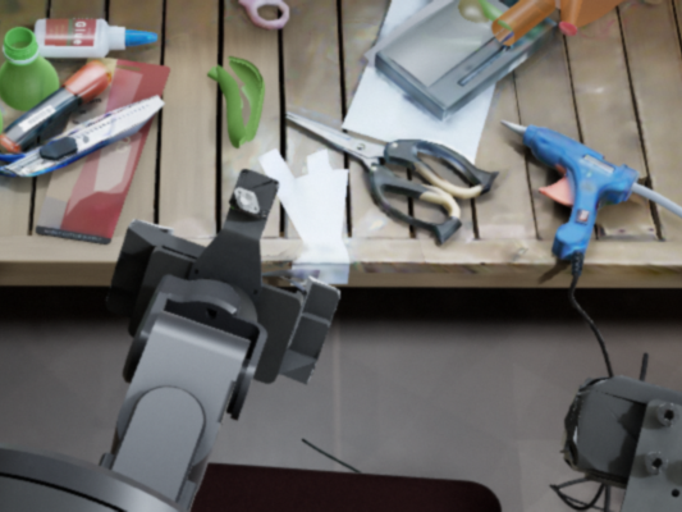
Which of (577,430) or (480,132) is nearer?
(577,430)

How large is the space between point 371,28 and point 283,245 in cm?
25.5

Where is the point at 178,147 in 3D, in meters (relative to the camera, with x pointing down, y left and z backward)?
(-0.090, 0.136, -1.496)

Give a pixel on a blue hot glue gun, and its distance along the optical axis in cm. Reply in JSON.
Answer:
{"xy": [584, 188], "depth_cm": 146.5}

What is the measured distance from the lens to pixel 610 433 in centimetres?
54.7

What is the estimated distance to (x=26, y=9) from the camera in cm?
157.8

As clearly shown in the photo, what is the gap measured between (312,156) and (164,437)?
52.7 centimetres

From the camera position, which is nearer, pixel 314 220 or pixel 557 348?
pixel 314 220

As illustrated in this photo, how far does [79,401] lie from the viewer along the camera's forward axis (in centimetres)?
175.3

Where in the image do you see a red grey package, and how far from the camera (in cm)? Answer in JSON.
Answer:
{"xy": [71, 211], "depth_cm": 144.6}

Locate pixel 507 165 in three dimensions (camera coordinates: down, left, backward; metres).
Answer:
(-0.076, -0.140, -1.509)

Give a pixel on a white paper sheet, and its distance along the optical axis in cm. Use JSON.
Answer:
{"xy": [462, 131], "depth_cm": 152.6}

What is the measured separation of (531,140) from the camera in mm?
1501

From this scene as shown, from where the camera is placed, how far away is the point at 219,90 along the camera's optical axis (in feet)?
6.578

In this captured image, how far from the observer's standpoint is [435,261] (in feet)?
4.737

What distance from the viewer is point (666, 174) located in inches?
59.65

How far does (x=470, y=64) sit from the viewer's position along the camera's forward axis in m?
1.546

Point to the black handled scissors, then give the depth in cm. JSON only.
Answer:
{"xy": [481, 178], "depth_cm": 148.4}

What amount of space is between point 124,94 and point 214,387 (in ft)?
1.749

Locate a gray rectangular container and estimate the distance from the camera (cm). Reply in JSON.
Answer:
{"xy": [412, 53], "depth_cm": 154.3}

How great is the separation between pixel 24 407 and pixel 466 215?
1.721 ft

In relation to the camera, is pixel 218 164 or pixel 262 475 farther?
pixel 218 164
